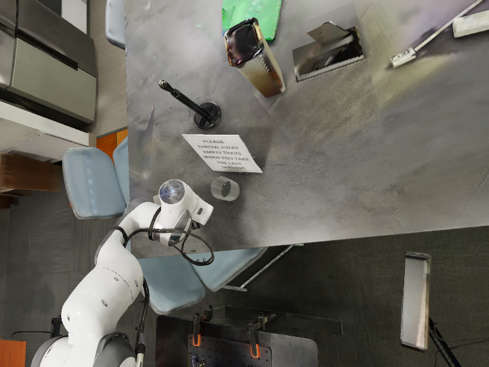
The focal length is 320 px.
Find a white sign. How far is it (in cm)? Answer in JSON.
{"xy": [218, 152], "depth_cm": 108.4}
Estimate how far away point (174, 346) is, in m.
1.185
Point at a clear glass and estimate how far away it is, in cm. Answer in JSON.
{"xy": [230, 191], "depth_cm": 110.6}
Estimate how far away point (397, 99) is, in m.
0.972
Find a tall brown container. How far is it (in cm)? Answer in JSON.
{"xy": [263, 76], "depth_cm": 102.9}
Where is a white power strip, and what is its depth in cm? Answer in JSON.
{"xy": [482, 20], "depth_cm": 87.4}
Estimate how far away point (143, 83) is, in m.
1.521
